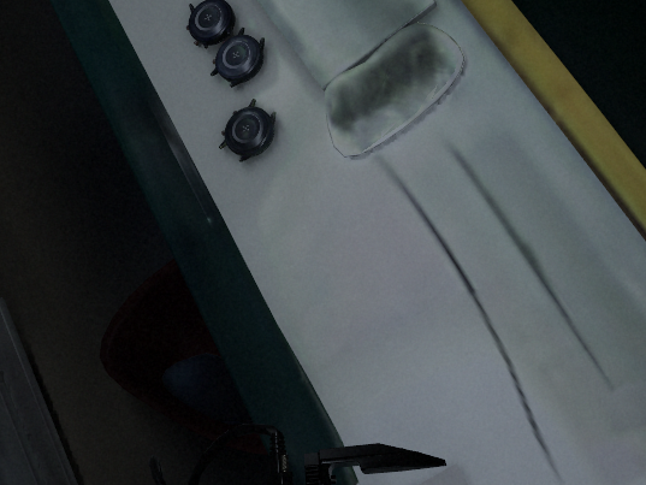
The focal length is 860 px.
Operator: Distance, pixel (205, 80) to pixel (415, 267)? (Unit: cm)
Robot: 30.7
Operator: Looking at this photo, would you say pixel (415, 267) is nearer to the camera than pixel (205, 80)?
Robot: yes
Operator: Which is the far one, pixel (171, 289) or pixel (294, 419)?
Robot: pixel (171, 289)
